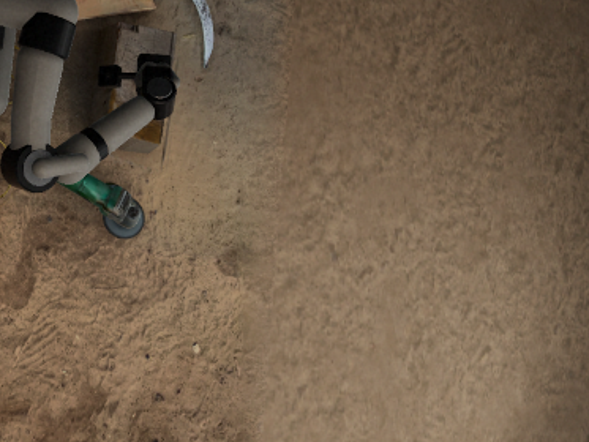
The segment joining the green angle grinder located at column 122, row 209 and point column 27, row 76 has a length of 2.4 ft.
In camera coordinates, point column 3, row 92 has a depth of 7.3 ft.
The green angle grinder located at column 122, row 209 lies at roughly 8.1 ft from the camera.
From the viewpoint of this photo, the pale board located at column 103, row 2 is 8.5 ft away.
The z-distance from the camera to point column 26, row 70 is 5.9 ft.
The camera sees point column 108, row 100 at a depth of 8.2 ft.
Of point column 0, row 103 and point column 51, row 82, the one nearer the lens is point column 51, row 82.
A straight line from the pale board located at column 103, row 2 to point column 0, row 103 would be 1.6 ft long.
